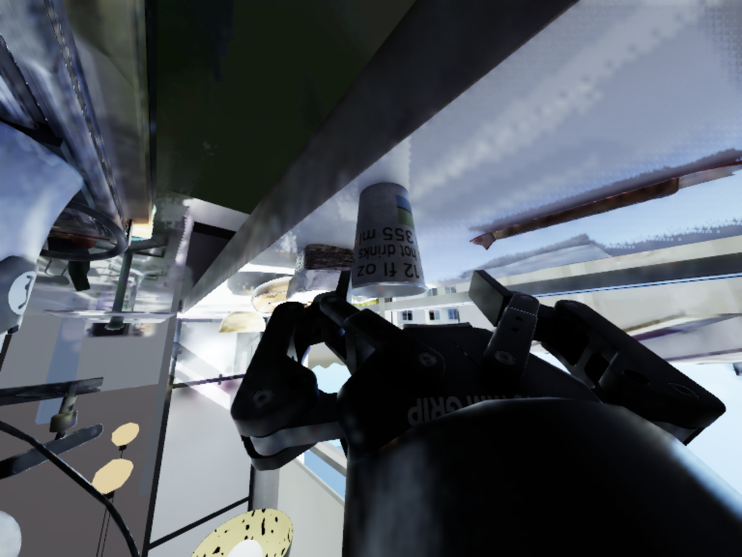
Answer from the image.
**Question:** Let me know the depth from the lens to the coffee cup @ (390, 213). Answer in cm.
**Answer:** 22.5

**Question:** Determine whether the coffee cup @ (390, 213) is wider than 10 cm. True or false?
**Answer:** False

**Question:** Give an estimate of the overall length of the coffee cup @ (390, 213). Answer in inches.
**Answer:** 5.3

